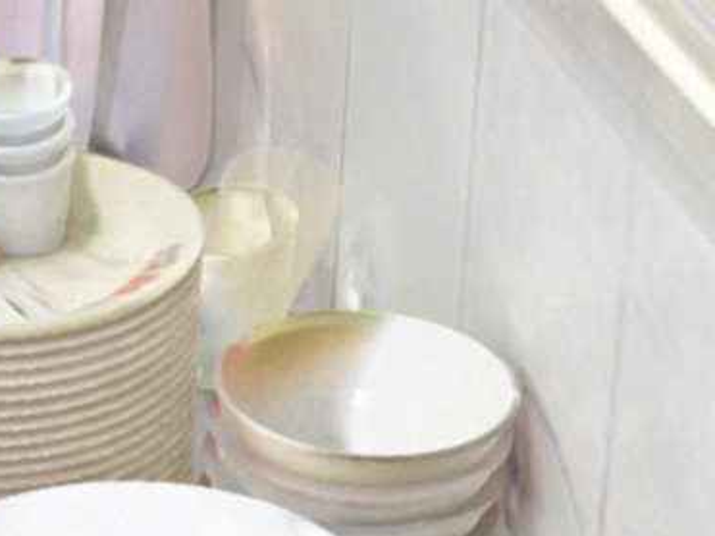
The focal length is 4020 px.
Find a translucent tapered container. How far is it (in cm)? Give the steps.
Pixel: (291, 174)
Opposite edges: (225, 292), (305, 154)
Size in pixels = sqrt((305 - 225)^2 + (292 - 154)^2) = 160 px
Actual size ≈ 8.3 cm
Depth = focal length * actual size / size in pixels = 4020 * 8.3 / 160 = 208.5 cm
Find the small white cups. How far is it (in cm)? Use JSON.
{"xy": [33, 207], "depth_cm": 182.0}
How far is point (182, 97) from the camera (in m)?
2.257
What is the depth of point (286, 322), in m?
1.855
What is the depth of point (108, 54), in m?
2.220
